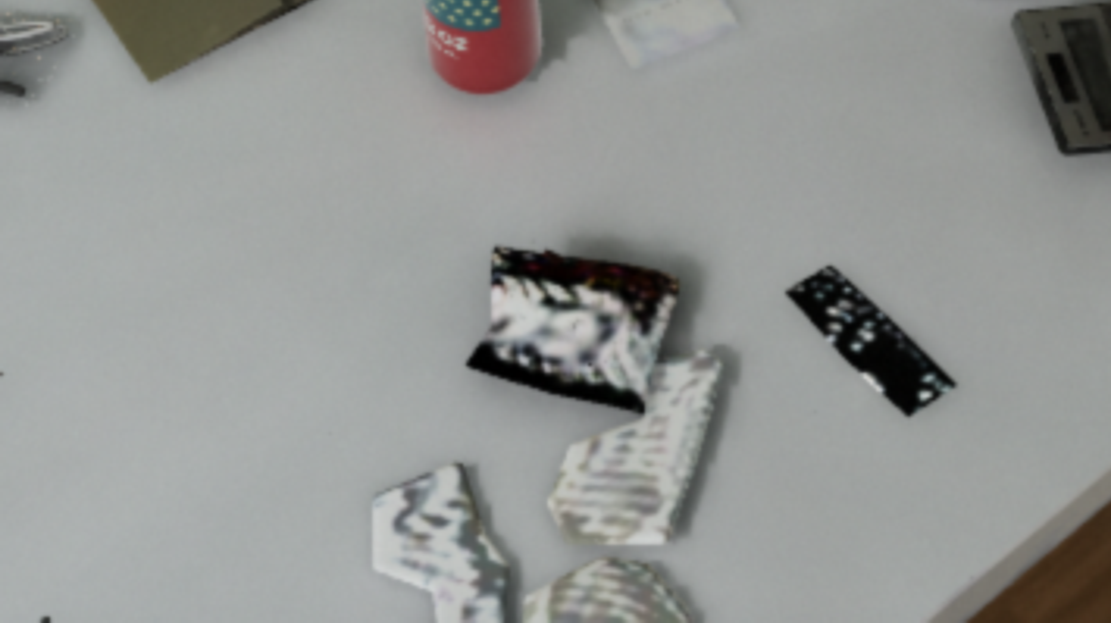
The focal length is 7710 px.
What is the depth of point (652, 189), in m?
4.357
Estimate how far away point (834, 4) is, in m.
4.438
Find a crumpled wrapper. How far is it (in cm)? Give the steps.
Pixel: (561, 302)
Opposite edges: (491, 306), (660, 344)
Size in the image = √((660 - 491)² + (344 - 306)²) = 173 px
Real size ≈ 9.6 cm
Distance = focal length · real size / size in the image = 7710 · 9.6 / 173 = 427.8 cm
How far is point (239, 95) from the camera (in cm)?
440.0
